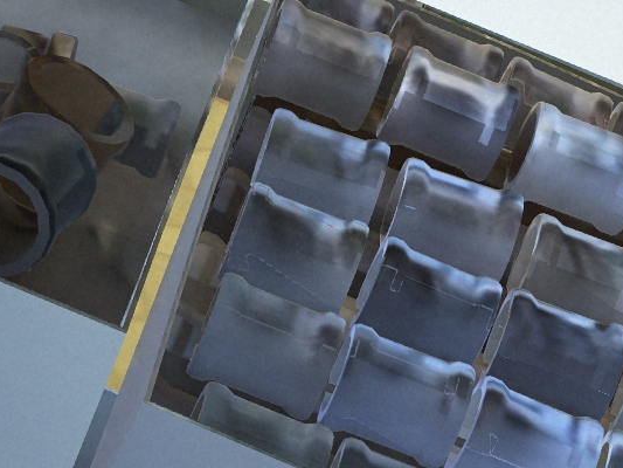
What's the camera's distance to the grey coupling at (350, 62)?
88.5 cm from the camera.
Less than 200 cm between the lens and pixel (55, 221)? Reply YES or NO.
YES.
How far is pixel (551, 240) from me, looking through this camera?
The camera is 85.6 cm from pixel (551, 240).
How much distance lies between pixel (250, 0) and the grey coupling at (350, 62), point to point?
4.6 cm
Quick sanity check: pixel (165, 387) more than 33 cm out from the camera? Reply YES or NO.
YES.
